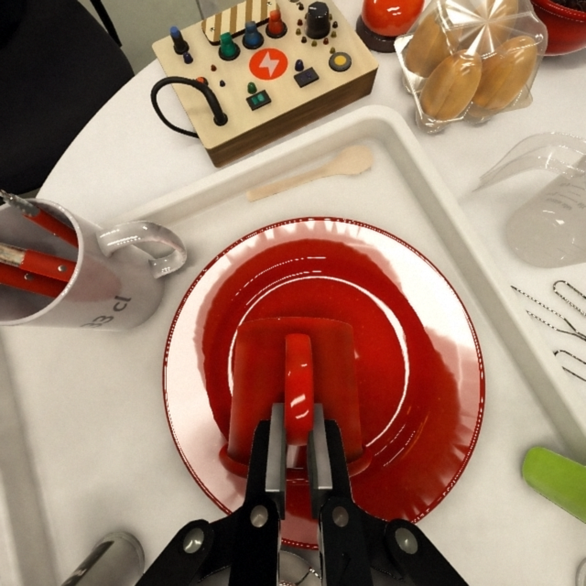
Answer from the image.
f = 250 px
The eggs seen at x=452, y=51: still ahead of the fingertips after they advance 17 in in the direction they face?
no

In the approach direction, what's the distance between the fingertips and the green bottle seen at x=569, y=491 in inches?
0.4 in

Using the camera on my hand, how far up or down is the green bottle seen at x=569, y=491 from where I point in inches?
down by 3.4 in

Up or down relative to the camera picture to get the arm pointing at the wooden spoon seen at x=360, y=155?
up

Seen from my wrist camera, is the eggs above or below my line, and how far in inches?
up by 7.4 in

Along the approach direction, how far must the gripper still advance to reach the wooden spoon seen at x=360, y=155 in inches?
8.4 in

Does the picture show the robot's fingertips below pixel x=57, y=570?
no

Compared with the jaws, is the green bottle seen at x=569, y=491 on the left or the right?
right

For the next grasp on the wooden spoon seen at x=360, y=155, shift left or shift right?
right

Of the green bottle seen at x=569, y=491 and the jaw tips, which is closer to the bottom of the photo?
the green bottle seen at x=569, y=491

